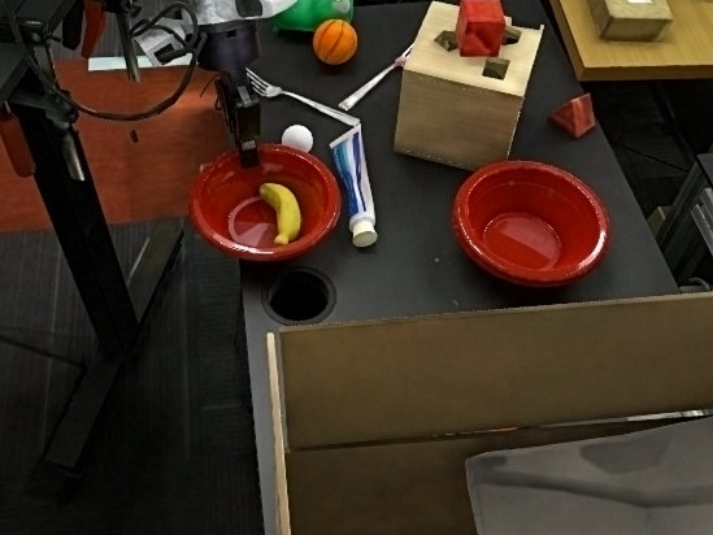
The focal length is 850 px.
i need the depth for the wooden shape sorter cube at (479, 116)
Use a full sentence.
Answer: The photo places the wooden shape sorter cube at (479, 116) at a depth of 1.03 m.
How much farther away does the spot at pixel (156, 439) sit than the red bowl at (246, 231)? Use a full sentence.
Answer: How much farther the spot at pixel (156, 439) is than the red bowl at (246, 231) from the camera: 0.62 m.
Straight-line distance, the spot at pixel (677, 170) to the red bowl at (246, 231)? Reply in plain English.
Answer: Straight-line distance, the spot at pixel (677, 170) to the red bowl at (246, 231): 1.46 m.
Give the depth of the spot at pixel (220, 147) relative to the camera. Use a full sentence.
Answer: From where the picture was taken, the spot at pixel (220, 147) is about 2.11 m away.
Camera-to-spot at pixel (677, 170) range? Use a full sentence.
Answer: The camera is separated from the spot at pixel (677, 170) by 2.15 m.
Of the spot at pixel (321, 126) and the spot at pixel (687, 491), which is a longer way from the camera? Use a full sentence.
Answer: Between the spot at pixel (321, 126) and the spot at pixel (687, 491), the more distant from the lens is the spot at pixel (321, 126).
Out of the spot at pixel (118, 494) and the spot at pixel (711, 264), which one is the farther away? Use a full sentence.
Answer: In terms of distance to the camera, between the spot at pixel (118, 494) and the spot at pixel (711, 264) the larger belongs to the spot at pixel (118, 494).
